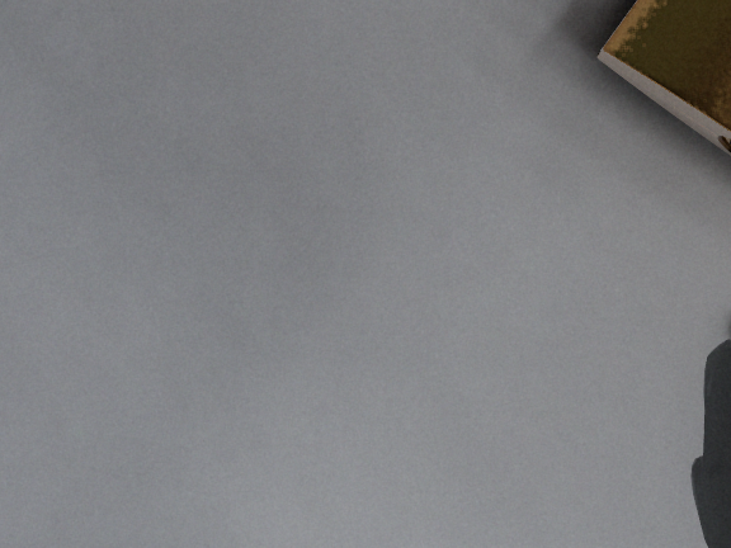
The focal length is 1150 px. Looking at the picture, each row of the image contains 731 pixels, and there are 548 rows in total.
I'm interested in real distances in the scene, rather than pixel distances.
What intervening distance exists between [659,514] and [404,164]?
0.07 meters

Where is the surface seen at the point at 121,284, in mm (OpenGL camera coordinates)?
(-39, -2, -184)

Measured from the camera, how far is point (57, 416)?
186mm

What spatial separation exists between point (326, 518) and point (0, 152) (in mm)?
79

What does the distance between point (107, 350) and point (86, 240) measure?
0.059 ft

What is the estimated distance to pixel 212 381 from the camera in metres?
0.18

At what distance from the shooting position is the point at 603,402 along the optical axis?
6.89 inches

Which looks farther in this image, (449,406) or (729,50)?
(449,406)

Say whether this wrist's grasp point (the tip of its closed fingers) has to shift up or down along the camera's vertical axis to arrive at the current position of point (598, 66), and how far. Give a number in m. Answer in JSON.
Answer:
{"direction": "up", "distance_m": 0.037}

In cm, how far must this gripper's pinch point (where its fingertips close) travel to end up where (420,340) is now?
8.8

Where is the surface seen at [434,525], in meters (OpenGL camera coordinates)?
(0.011, -0.039, -0.179)

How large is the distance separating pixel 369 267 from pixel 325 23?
3.8 centimetres

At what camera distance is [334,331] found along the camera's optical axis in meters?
0.18

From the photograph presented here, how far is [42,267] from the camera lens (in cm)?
18.6

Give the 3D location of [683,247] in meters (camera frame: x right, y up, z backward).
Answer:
(0.047, 0.004, -0.173)

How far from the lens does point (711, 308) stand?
17.3 centimetres

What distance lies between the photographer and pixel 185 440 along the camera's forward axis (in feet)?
0.60

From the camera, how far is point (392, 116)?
178 millimetres

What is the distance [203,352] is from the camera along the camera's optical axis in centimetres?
18.3

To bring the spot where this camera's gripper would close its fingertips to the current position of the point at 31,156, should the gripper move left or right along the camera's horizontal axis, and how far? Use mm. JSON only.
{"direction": "left", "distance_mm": 44}

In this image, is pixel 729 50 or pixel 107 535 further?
pixel 107 535

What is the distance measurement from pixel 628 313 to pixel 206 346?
6.5cm

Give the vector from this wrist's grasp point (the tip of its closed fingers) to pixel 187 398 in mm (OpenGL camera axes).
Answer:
(-18, -14, -91)

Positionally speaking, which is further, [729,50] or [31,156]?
[31,156]

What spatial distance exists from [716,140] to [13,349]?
0.373 ft
